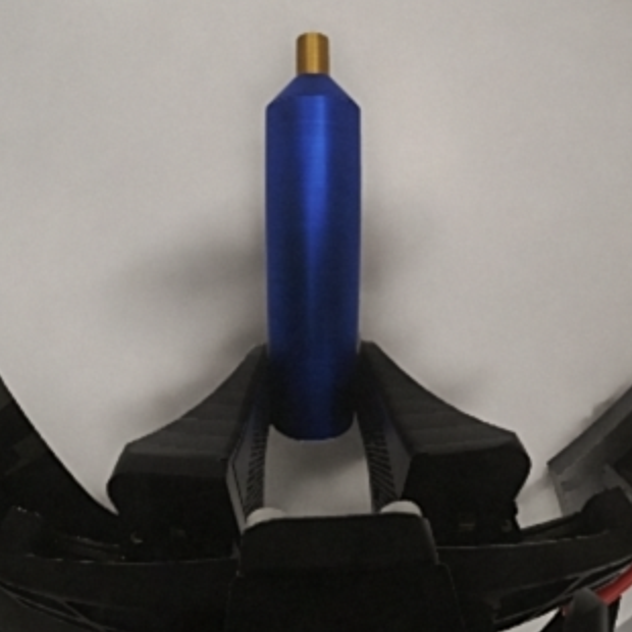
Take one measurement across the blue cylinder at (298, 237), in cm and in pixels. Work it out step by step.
Physical span ≈ 2.6 cm
Opposite edges: (265, 237), (360, 237)
Span in pixels = 360 − 265 = 95 px
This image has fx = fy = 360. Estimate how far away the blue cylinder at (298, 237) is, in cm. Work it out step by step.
Distance from the camera = focal length × physical span / span in pixels = 360 × 2.6 / 95 = 9.9 cm
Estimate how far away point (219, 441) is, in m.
0.06
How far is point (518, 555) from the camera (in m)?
0.04
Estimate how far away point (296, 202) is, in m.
0.09
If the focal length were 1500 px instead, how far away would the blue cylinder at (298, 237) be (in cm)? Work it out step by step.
Distance from the camera = focal length × physical span / span in pixels = 1500 × 2.6 / 95 = 41.1 cm
